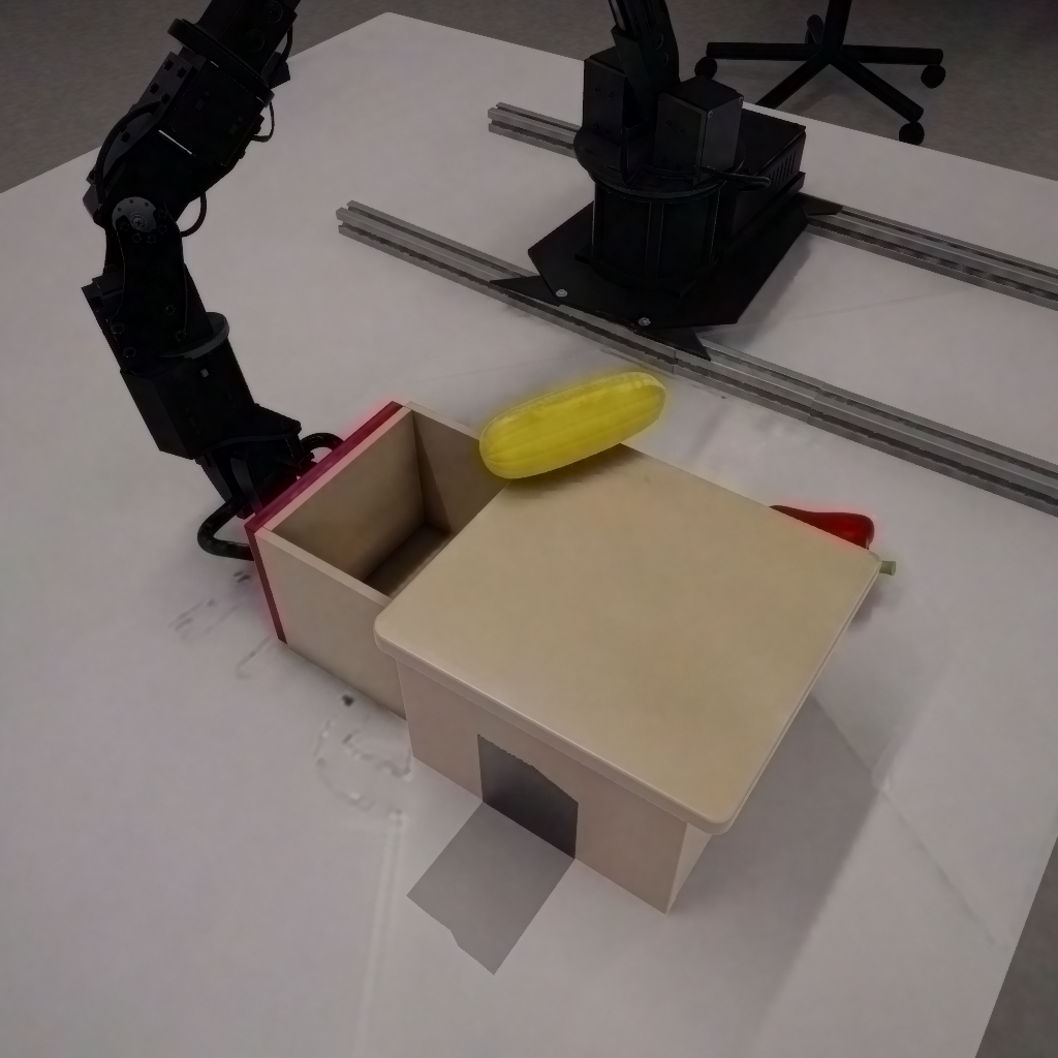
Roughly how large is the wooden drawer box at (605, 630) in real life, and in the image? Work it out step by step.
Physical size ≈ 15.6 cm
Endpoints: (455, 536), (781, 740)
Apparent size = √((781 − 455)² + (740 − 536)²) = 385 px
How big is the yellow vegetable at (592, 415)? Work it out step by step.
Physical size ≈ 9.2 cm
Endpoints: (482, 457), (666, 388)
Apparent size = √((666 − 482)² + (457 − 388)²) = 197 px
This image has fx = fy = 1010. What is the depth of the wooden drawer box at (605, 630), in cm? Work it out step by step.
Distance from the camera = focal length × physical size / apparent size = 1010 × 15.6 / 385 = 40.9 cm
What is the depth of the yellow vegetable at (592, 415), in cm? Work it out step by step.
Distance from the camera = focal length × physical size / apparent size = 1010 × 9.2 / 197 = 47.2 cm
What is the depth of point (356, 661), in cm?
47.6
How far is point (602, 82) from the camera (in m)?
0.643
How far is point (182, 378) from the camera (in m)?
0.471
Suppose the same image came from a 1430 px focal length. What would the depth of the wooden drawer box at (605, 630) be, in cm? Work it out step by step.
Distance from the camera = focal length × physical size / apparent size = 1430 × 15.6 / 385 = 57.9 cm
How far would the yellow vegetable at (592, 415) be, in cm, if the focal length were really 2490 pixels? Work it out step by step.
Distance from the camera = focal length × physical size / apparent size = 2490 × 9.2 / 197 = 116.3 cm
